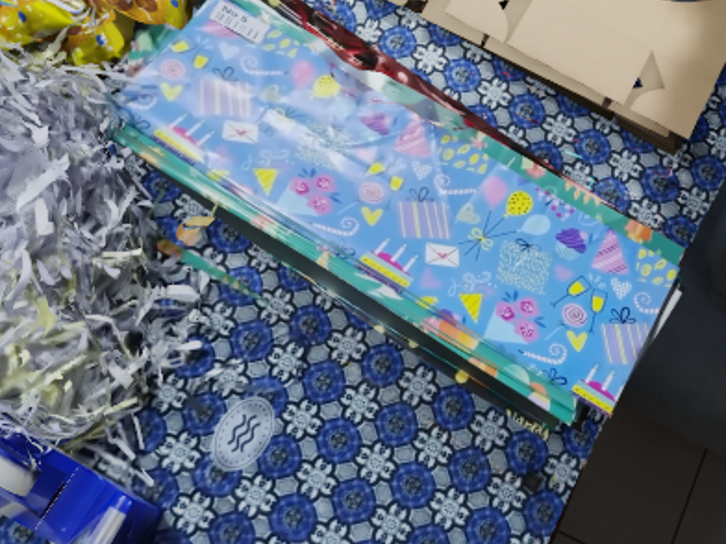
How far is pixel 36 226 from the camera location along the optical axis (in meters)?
0.777

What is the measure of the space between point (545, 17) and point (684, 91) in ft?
0.524

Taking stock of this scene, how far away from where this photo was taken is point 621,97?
95.9 centimetres

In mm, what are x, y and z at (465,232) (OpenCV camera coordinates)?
(95, -37, 902)

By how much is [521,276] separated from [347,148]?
0.202m

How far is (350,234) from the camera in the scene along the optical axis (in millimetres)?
880

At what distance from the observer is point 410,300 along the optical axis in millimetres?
863

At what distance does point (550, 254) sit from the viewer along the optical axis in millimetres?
904

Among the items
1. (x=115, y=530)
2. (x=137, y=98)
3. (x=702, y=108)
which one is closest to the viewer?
(x=115, y=530)

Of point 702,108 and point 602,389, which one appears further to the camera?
point 702,108

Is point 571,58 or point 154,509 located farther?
point 571,58

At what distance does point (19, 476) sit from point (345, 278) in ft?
0.983

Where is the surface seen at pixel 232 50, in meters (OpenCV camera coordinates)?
(-0.124, -0.211, 0.940)

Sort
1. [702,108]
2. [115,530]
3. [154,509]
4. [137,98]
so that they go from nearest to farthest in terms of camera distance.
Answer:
[115,530]
[154,509]
[137,98]
[702,108]

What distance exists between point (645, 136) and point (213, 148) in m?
0.424

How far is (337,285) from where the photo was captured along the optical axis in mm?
880

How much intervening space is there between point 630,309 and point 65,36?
57.1 centimetres

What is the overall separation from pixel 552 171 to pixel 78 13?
470 millimetres

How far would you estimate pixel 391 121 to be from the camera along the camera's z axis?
93.6cm

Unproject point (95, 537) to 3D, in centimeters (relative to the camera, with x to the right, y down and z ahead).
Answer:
(-20.1, 20.0, 76.9)

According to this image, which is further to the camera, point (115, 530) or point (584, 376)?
point (584, 376)

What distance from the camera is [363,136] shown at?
0.928 metres

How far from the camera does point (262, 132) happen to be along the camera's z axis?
91.2 cm
